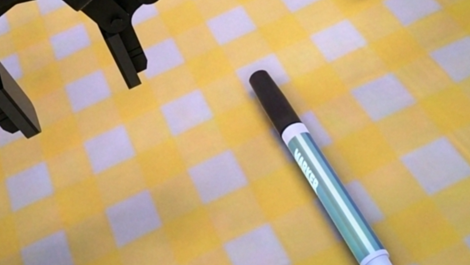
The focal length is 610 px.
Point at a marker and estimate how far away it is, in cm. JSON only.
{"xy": [375, 259], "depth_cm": 30.2}
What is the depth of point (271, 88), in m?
0.377
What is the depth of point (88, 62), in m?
0.448
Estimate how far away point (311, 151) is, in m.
0.344
